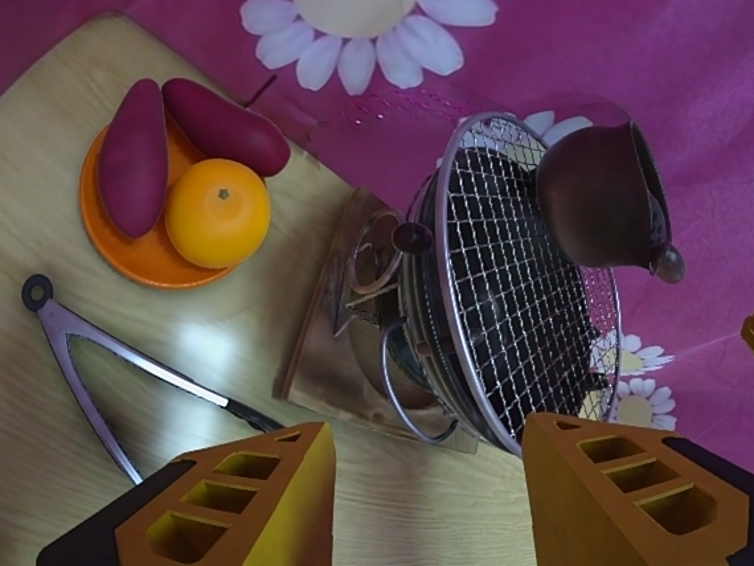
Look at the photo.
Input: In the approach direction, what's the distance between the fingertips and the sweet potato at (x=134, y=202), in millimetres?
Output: about 120 millimetres
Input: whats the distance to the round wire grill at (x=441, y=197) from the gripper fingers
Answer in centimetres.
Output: about 11.8 centimetres
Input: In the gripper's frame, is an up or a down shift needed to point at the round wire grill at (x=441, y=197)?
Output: up
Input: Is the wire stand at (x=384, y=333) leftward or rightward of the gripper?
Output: left
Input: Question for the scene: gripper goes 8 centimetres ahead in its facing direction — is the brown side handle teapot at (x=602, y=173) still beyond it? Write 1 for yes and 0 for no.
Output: 1
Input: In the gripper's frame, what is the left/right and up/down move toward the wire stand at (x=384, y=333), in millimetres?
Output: 19 millimetres left, 30 millimetres down
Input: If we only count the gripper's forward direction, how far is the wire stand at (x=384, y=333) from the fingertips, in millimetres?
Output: about 99 millimetres
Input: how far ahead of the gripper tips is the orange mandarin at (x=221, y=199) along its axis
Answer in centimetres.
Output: about 14.8 centimetres
